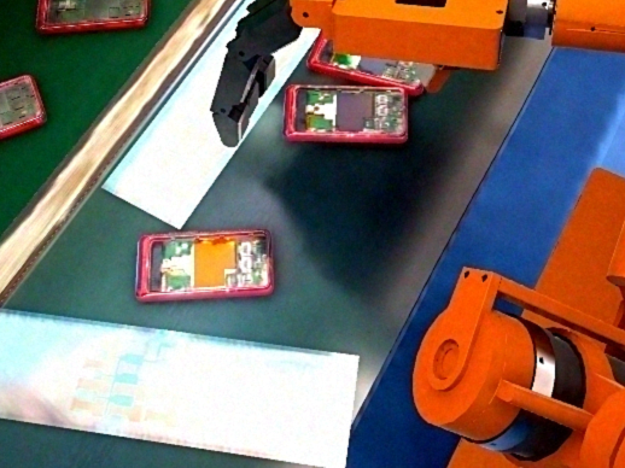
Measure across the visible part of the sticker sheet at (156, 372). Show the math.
Actual size ≈ 9.6 cm
Edge pixels: (147, 440), (162, 329)
Size in pixels = √((162 − 147)² + (440 − 329)²) = 112 px
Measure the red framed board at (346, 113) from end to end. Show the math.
Actual size ≈ 12.3 cm
Edge pixels: (283, 112), (407, 115)
Size in pixels = √((407 − 283)² + (115 − 112)²) = 124 px
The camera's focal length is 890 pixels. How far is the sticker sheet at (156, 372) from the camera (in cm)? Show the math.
Distance from the camera = focal length × actual size ÷ size in pixels = 890 × 9.6 ÷ 112 = 76.3 cm
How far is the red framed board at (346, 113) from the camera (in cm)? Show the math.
Distance from the camera = focal length × actual size ÷ size in pixels = 890 × 12.3 ÷ 124 = 88.3 cm
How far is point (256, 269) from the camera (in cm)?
80.0
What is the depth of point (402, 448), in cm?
140.9
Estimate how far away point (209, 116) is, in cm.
89.7
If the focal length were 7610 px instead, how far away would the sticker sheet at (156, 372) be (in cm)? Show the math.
Distance from the camera = focal length × actual size ÷ size in pixels = 7610 × 9.6 ÷ 112 = 652.3 cm
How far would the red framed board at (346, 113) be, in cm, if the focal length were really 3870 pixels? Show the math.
Distance from the camera = focal length × actual size ÷ size in pixels = 3870 × 12.3 ÷ 124 = 383.9 cm
